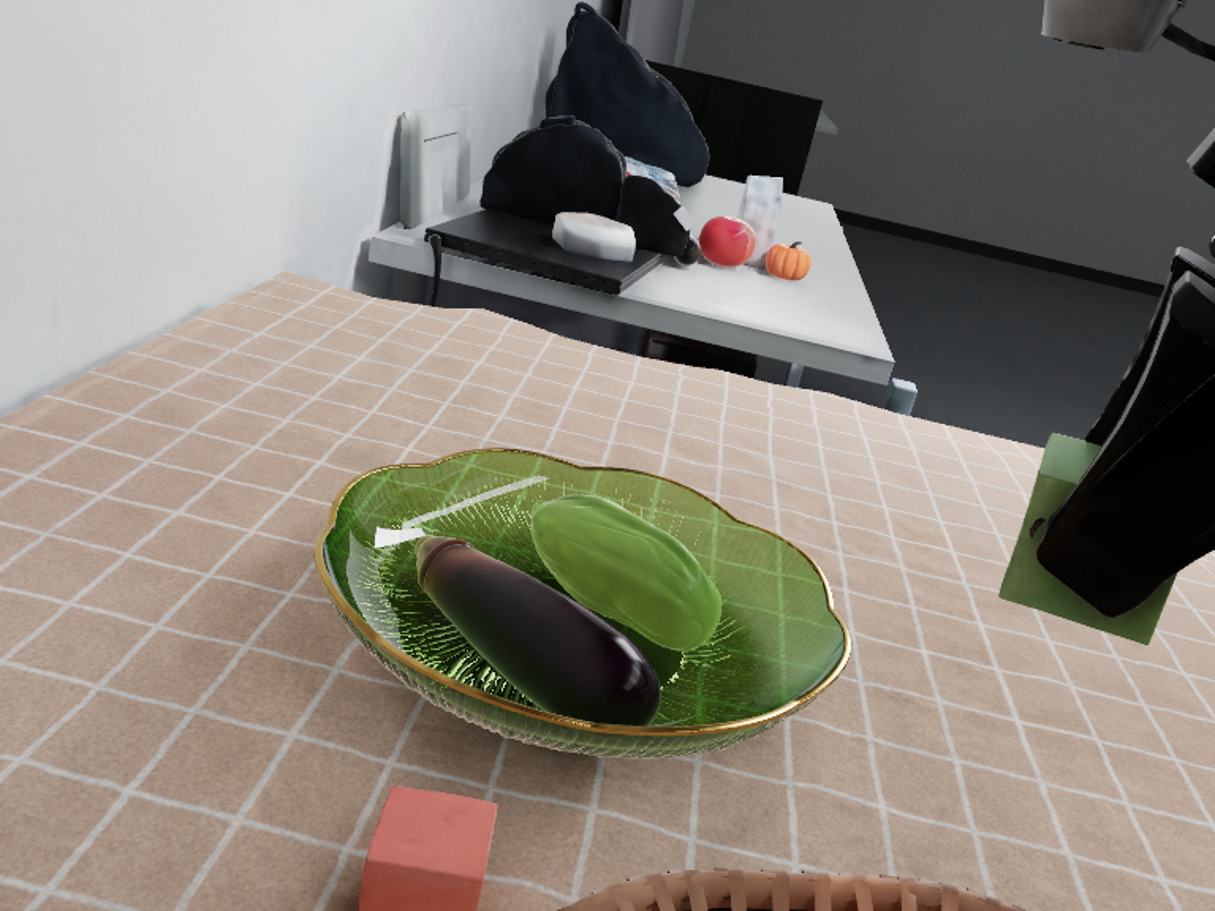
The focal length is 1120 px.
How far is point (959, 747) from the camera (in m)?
0.514
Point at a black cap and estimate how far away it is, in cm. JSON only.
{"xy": [587, 160], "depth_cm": 139.0}
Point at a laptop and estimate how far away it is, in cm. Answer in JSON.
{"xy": [502, 231], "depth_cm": 132.8}
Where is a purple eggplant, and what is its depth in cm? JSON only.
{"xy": [614, 677], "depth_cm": 43.0}
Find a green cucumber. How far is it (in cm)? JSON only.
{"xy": [666, 595], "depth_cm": 49.7}
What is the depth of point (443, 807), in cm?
35.6
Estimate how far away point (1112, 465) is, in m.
0.246
